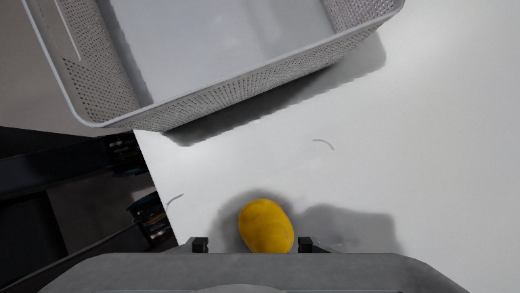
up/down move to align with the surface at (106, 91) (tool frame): Up by 15 centimeters.
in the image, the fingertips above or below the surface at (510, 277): Above.
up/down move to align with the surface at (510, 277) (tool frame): Down by 12 centimeters.
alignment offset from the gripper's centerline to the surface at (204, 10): Left by 8 centimeters / up by 29 centimeters.
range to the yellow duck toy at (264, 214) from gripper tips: 10 centimeters.
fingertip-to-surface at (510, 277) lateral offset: Right by 39 centimeters.
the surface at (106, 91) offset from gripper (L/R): Left by 18 centimeters.
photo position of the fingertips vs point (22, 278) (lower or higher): Higher.
